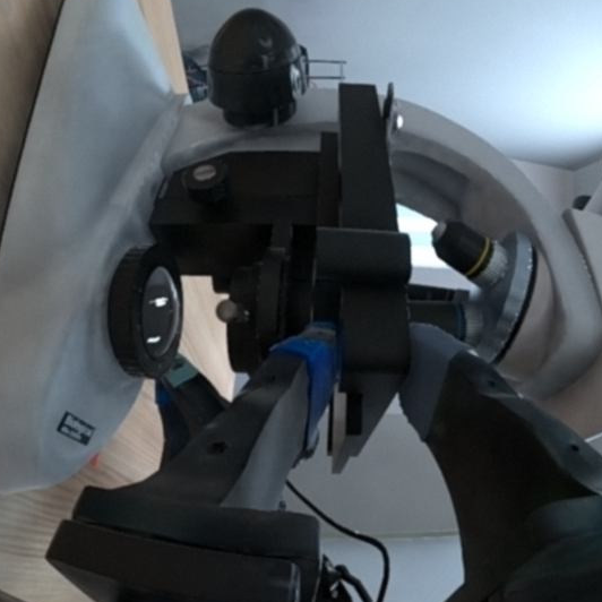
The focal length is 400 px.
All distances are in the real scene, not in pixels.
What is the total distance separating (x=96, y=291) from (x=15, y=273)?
1.76 inches

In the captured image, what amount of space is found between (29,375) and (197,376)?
0.151 meters

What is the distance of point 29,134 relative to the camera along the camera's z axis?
154mm

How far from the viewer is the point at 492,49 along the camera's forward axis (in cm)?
119.1

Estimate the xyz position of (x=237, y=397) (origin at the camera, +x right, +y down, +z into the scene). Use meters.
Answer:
(-0.012, 0.018, 0.073)

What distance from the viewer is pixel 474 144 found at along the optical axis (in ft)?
0.664

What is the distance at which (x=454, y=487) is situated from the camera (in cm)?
8.2

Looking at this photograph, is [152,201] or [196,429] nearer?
[152,201]

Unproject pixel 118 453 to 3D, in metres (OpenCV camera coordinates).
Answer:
(-0.152, 0.124, 0.287)

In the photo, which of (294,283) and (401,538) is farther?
(401,538)

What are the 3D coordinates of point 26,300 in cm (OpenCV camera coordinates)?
(-11.8, -0.2, 14.2)

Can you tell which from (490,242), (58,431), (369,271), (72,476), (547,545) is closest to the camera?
(547,545)

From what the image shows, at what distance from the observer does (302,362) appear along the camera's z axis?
0.084 meters

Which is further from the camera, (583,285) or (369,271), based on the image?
(583,285)

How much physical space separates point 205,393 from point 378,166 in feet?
0.657

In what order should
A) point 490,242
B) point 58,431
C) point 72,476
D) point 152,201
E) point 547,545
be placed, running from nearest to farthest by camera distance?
point 547,545, point 58,431, point 490,242, point 152,201, point 72,476

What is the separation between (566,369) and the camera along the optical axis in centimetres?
14.3

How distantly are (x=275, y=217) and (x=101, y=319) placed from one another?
9.1 centimetres

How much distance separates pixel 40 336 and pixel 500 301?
0.621 ft

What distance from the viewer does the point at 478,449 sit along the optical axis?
7.3cm

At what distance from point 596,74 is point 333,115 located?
1.731 meters

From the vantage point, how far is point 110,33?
173mm

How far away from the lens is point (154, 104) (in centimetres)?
21.6
